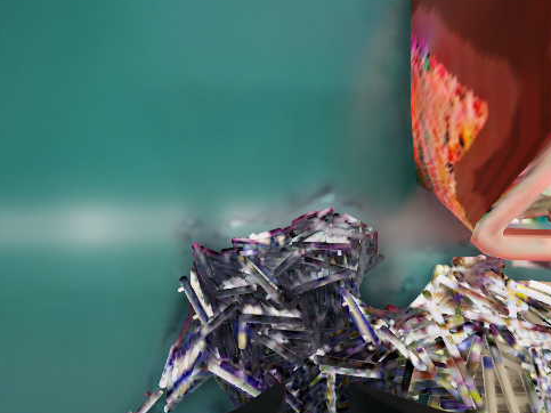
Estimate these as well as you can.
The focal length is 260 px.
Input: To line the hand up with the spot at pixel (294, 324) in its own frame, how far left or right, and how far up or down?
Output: left 6 millimetres, then up 19 millimetres
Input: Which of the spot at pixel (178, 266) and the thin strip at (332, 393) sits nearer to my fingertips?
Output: the thin strip at (332, 393)
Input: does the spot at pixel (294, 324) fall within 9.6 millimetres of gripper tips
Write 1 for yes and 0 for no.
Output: 0
